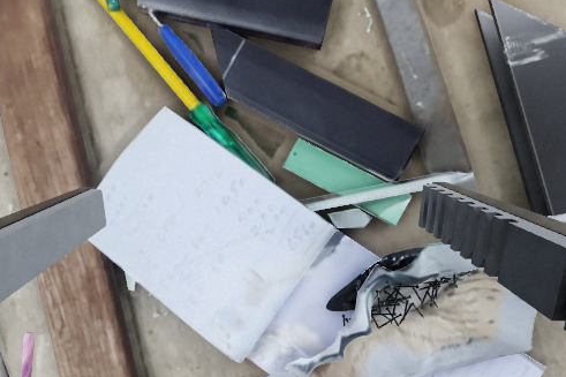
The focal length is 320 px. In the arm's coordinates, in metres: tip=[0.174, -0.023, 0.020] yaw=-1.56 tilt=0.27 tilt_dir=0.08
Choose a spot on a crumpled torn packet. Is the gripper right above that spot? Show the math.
Crumpled torn packet: pixel (481, 324)
Spot straight below the gripper: (264, 203)
Offset right in the picture ≈ 0.129 m
Offset up in the picture ≈ -0.074 m
Picture right, in the arm's axes = (cos(yaw), sin(yaw)) = (cos(-1.56), sin(-1.56)) = (0.011, -1.000)
Picture up, in the arm's axes = (-sin(yaw), cos(yaw)) = (1.000, 0.011)
Move = offset right × picture right + offset up × picture up = 0.129 × (0.011, -1.000) + (-0.074) × (1.000, 0.011) = (-0.073, -0.130) m
Goal = tip + move = (0.174, -0.023) + (-0.073, -0.130) = (0.101, -0.153) m
Distance to move = √((-0.073)² + (-0.130)²) = 0.149 m
Lined up (within 0.02 m)? 0.149 ≥ 0.02, so no
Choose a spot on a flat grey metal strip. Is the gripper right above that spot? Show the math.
Flat grey metal strip: pixel (437, 107)
Spot straight below the gripper: (264, 203)
Offset right in the picture ≈ 0.117 m
Offset up in the picture ≈ 0.063 m
Picture right, in the arm's axes = (cos(yaw), sin(yaw)) = (cos(-1.56), sin(-1.56)) = (0.011, -1.000)
Picture up, in the arm's axes = (-sin(yaw), cos(yaw)) = (1.000, 0.011)
Move = offset right × picture right + offset up × picture up = 0.117 × (0.011, -1.000) + 0.063 × (1.000, 0.011) = (0.064, -0.116) m
Goal = tip + move = (0.174, -0.023) + (0.064, -0.116) = (0.238, -0.139) m
Distance to move = √(0.064² + (-0.116)²) = 0.132 m
Lined up (within 0.02 m)? 0.132 ≥ 0.02, so no
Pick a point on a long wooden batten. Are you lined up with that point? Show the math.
Long wooden batten: pixel (24, 62)
Spot straight below the gripper: (264, 203)
Offset right in the picture ≈ -0.167 m
Offset up in the picture ≈ 0.101 m
Picture right, in the arm's axes = (cos(yaw), sin(yaw)) = (cos(-1.56), sin(-1.56)) = (0.011, -1.000)
Picture up, in the arm's axes = (-sin(yaw), cos(yaw)) = (1.000, 0.011)
Move = offset right × picture right + offset up × picture up = -0.167 × (0.011, -1.000) + 0.101 × (1.000, 0.011) = (0.099, 0.168) m
Goal = tip + move = (0.174, -0.023) + (0.099, 0.168) = (0.273, 0.145) m
Distance to move = √(0.099² + 0.168²) = 0.195 m
Lined up (within 0.02 m)? 0.195 ≥ 0.02, so no
